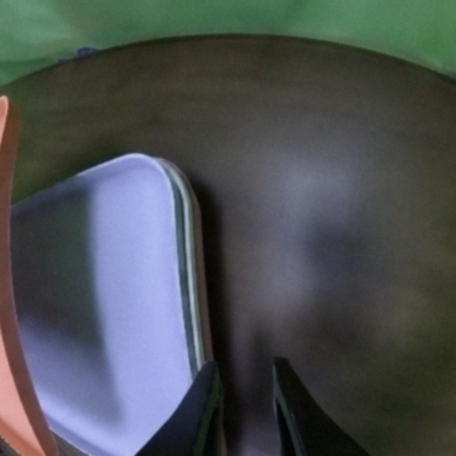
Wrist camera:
1. How far does the hand have to reach forward to get level with pixel (325, 231)?
around 6.1 cm
2. How far forward must the end effector still travel before its fingertips draw level with pixel (360, 64)?
around 9.7 cm
3. how much do i slide the jaws over and up or down so they're lined up on pixel (360, 64)
right 7.6 cm; up 13.1 cm
4. need to line the fingers up with pixel (325, 231), which way, left or right?
right
5. For alignment with pixel (325, 231), how much vertical motion in the tool frame does the gripper need?
up 3.1 cm
6. How would the gripper need to translate, in its own coordinates, for its tips to touch pixel (240, 222)?
left 0.1 cm; up 3.0 cm; forward 7.7 cm
